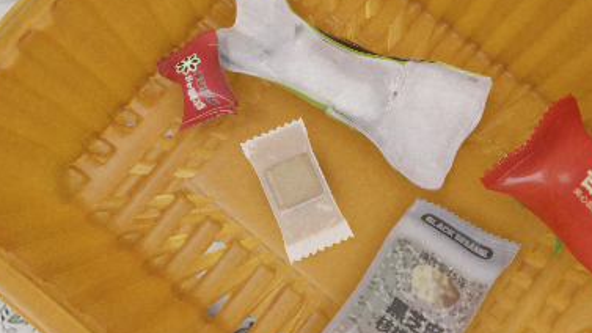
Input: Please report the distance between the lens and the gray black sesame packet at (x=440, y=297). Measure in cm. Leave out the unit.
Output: 22.9
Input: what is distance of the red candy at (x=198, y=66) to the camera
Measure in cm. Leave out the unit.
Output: 24.2
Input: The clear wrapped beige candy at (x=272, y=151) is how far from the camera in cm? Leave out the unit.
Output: 24.4
